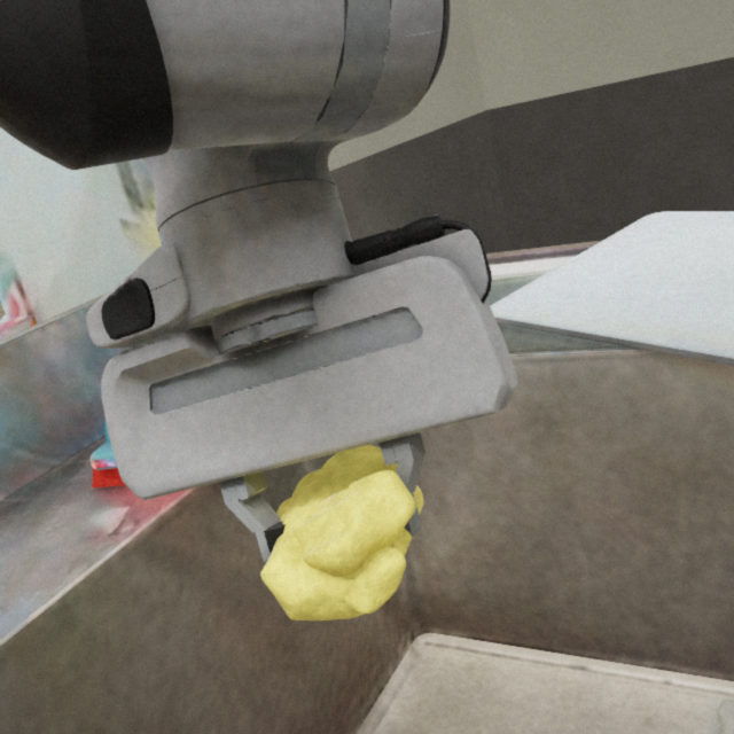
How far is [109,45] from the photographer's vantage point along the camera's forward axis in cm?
21.9

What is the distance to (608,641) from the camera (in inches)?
26.41

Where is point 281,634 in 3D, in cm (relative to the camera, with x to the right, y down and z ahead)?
(-6.4, 20.2, 58.9)

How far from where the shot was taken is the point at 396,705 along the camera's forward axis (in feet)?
2.298

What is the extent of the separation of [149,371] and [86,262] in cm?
51.8

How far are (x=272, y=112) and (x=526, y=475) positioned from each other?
0.445 m

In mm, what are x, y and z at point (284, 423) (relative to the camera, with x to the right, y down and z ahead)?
(-38, 26, 360)

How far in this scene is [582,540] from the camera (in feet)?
2.114

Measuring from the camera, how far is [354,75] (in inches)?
10.90

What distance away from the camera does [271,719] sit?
57.4 centimetres

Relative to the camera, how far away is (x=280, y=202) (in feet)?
1.106

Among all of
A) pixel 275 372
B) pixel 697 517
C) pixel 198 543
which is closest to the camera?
pixel 275 372

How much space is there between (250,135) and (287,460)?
15.0 centimetres

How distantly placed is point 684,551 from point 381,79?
0.469 m

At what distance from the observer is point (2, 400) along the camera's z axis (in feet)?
1.895

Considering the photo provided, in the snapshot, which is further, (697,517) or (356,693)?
(356,693)
